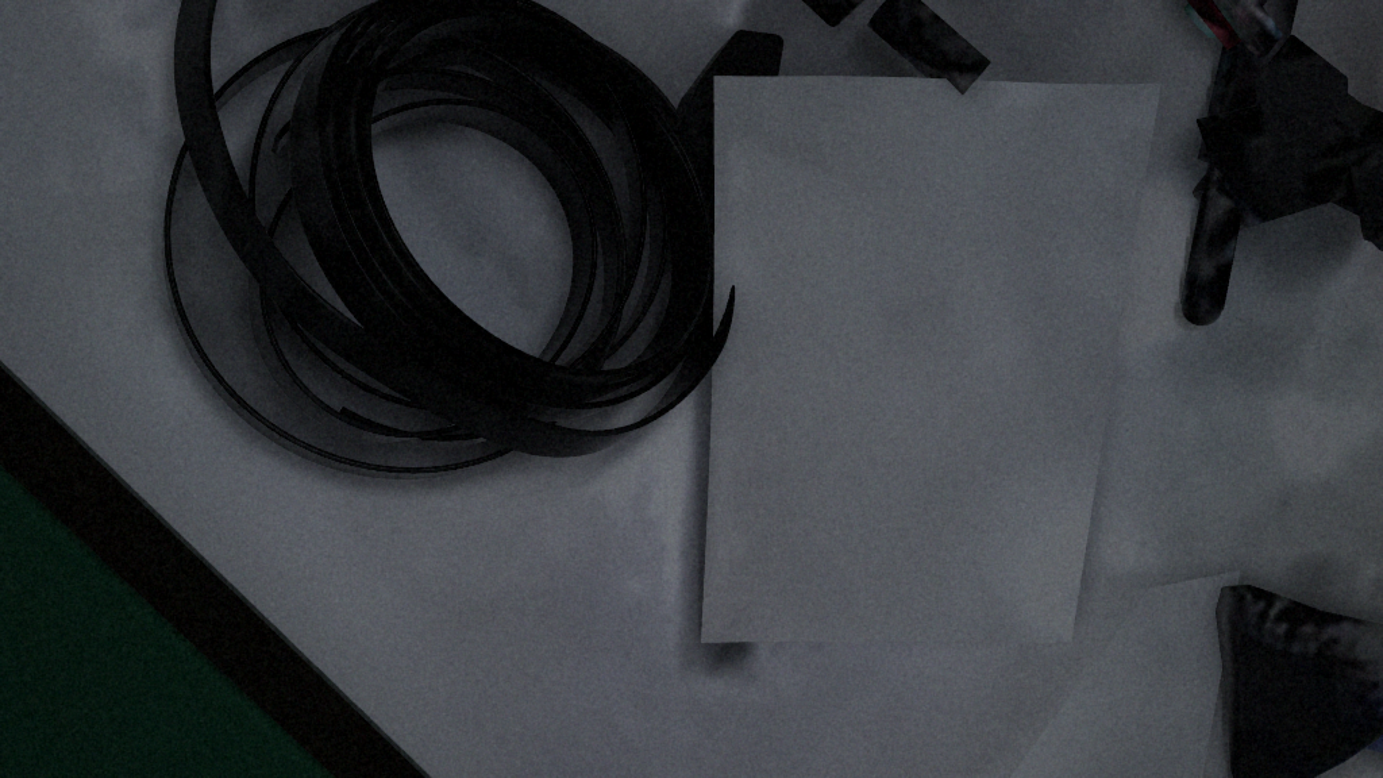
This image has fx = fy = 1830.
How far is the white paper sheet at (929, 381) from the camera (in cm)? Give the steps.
Actual size ≈ 26.5 cm
Edge pixels: (924, 641), (937, 78)
Size in pixels = √((937 - 924)² + (641 - 78)²) = 563 px
Depth = focal length × actual size / size in pixels = 1830 × 26.5 / 563 = 86.1 cm
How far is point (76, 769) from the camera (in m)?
0.719
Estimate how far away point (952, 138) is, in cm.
86.1
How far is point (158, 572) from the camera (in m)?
1.447
